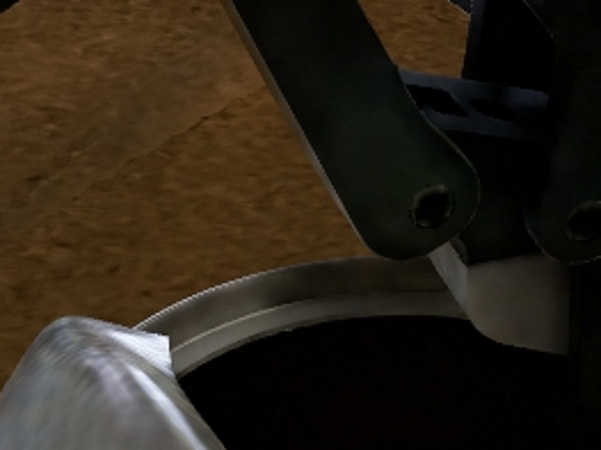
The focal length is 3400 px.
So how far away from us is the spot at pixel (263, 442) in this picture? approx. 43.5 cm
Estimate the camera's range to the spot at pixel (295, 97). approx. 35.1 cm
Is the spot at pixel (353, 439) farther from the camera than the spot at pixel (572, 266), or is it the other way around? the spot at pixel (353, 439)
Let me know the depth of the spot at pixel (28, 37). approx. 58.3 cm
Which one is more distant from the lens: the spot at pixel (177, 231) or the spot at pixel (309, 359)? the spot at pixel (177, 231)
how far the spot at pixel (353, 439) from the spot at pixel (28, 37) approx. 16.5 cm
